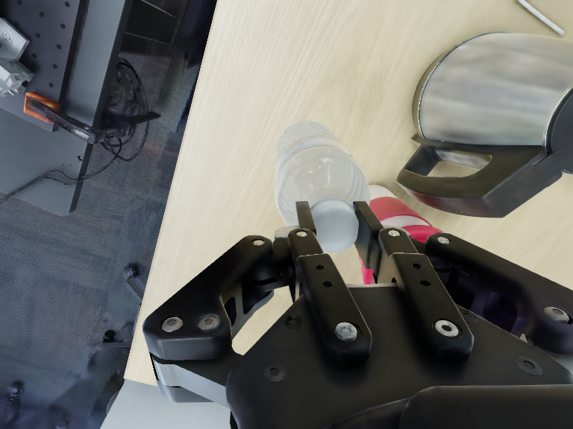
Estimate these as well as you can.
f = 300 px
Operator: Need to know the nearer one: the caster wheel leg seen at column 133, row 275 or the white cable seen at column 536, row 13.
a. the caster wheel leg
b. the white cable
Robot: b
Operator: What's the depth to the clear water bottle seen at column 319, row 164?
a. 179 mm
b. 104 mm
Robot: a
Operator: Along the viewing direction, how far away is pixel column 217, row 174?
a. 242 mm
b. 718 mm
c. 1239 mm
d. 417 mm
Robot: d
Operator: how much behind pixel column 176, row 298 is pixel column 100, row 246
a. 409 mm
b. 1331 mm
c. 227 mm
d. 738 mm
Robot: b
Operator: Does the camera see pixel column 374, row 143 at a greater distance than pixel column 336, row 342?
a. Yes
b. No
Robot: a
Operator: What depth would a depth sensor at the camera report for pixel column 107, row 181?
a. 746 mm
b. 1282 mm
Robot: b
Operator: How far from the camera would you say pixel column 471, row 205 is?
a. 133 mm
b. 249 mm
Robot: b
